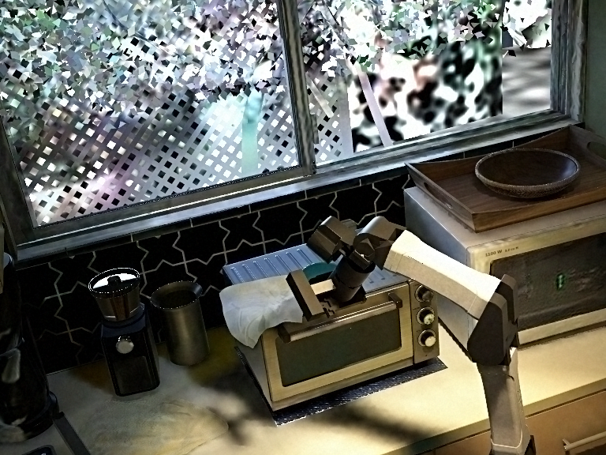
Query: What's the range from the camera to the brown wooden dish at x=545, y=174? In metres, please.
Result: Maybe 1.99 m.
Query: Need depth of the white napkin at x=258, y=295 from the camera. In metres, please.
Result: Roughly 1.75 m.
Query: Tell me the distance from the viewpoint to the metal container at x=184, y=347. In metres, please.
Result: Around 1.97 m.
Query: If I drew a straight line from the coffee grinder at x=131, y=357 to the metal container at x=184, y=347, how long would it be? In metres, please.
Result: Looks like 0.15 m.
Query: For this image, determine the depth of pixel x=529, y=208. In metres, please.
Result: Looks like 1.79 m.
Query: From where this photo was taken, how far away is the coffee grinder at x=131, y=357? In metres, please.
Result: It's roughly 1.86 m from the lens.
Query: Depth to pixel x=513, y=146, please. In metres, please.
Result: The depth is 2.23 m.
